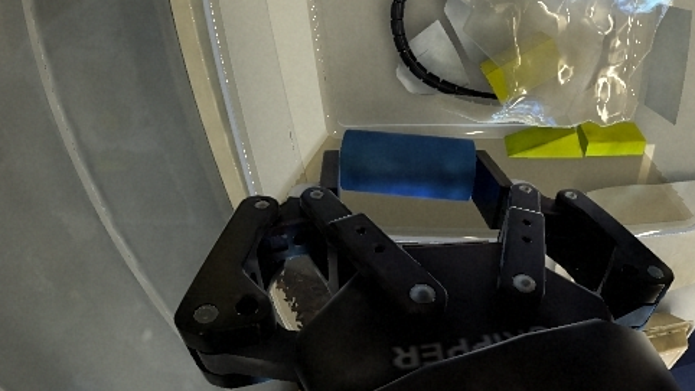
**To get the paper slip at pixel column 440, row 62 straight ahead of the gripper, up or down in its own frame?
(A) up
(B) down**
A

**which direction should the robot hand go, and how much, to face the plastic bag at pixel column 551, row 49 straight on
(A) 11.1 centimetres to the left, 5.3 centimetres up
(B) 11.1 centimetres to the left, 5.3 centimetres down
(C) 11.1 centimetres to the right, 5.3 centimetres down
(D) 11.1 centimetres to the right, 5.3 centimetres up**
D

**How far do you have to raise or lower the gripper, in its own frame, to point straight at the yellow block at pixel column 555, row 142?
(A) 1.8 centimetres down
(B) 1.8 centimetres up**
A

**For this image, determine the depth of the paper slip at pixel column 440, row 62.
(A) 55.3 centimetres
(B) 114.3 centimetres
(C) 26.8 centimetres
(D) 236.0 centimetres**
C

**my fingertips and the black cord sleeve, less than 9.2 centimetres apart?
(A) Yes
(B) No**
B

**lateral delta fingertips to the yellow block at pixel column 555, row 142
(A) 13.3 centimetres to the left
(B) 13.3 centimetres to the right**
B

